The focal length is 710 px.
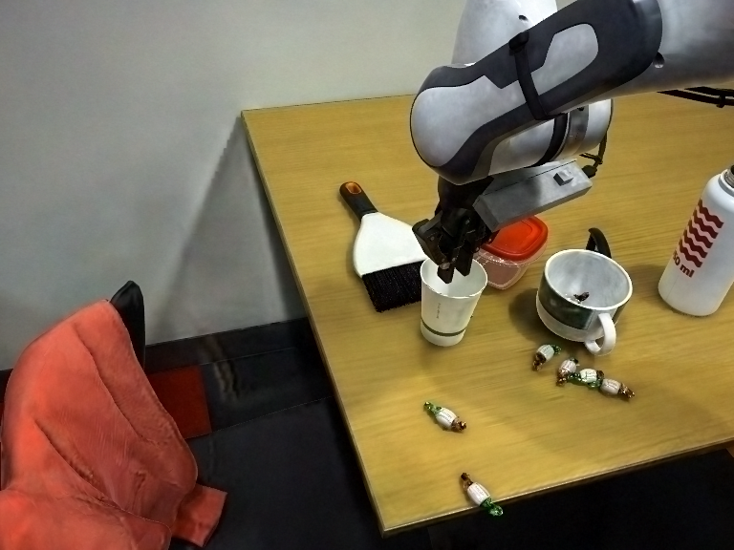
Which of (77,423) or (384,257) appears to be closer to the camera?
(77,423)

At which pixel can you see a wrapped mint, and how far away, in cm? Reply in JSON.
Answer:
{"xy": [451, 419], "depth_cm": 87.3}

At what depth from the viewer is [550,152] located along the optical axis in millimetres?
604

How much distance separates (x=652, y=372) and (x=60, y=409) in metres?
0.757

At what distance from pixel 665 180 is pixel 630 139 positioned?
14.0 cm

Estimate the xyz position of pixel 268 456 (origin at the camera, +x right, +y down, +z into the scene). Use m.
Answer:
(-0.160, 0.294, 1.144)

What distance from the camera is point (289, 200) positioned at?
3.935 feet

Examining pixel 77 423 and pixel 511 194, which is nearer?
pixel 511 194

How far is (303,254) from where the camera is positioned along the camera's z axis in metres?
1.101

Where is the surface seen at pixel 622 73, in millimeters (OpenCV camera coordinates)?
(156, -123, 434)

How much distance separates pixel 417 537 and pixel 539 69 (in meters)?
0.773

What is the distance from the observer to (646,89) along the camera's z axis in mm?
450

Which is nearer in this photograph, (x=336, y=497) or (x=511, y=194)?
(x=511, y=194)

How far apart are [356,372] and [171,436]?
0.976 ft

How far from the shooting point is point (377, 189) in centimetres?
123.9

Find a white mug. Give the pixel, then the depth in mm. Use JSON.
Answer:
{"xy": [564, 267], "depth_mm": 1033}

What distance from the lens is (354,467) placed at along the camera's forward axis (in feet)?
3.687

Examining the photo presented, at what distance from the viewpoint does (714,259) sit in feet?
3.227

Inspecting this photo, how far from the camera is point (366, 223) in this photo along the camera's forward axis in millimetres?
1120
